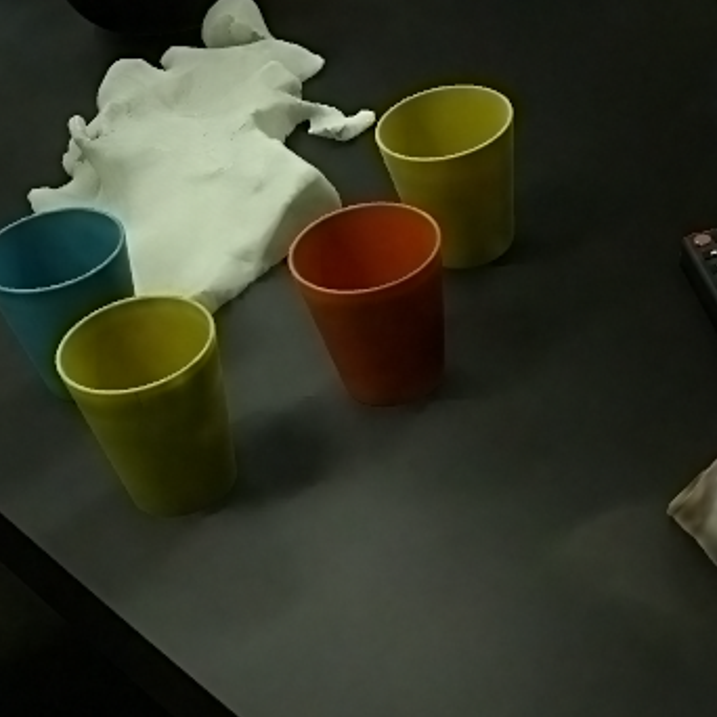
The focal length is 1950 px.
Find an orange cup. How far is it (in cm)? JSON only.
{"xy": [386, 288], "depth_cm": 97.5}
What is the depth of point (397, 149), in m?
1.121
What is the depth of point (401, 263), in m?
1.047
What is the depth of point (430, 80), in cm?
130.7
